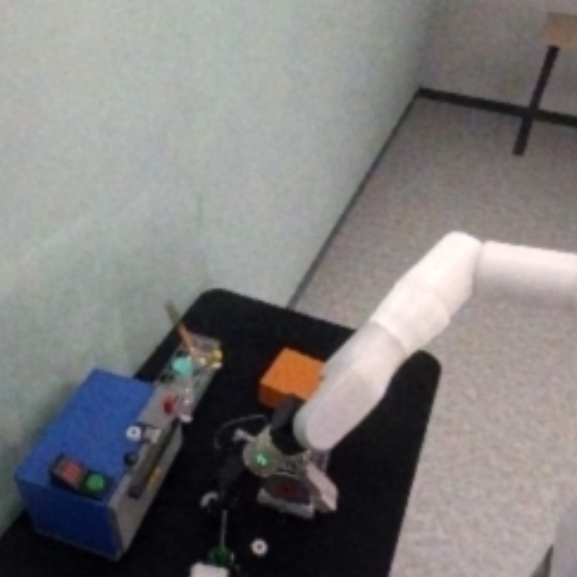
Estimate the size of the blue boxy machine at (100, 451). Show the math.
Physical span: about 27.9 cm
Opposite edges: (57, 538), (137, 379)
Span in the image = sqrt((137 - 57)^2 + (538 - 379)^2) = 178 px
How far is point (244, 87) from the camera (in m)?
1.346
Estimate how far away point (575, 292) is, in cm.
73.9
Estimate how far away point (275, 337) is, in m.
1.321
